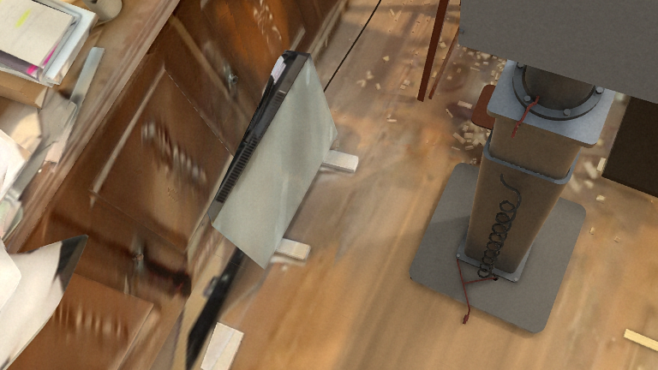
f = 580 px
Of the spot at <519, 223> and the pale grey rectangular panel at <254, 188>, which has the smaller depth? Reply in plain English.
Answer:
In the depth comparison of the spot at <519, 223> and the pale grey rectangular panel at <254, 188>, the closer one is the spot at <519, 223>.
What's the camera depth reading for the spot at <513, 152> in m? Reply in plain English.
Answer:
The spot at <513, 152> lies at roughly 1.01 metres from the camera.
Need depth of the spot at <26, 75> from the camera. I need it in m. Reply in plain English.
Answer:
In camera coordinates, the spot at <26, 75> has a depth of 1.12 metres.
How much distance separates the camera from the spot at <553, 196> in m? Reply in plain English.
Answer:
The distance from the camera to the spot at <553, 196> is 1.09 metres.
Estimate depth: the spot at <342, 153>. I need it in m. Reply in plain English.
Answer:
From the viewpoint of this photo, the spot at <342, 153> is 1.96 metres away.
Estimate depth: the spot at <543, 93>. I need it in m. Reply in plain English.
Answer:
The spot at <543, 93> sits 0.85 metres from the camera.
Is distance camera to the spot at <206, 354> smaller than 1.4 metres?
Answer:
no
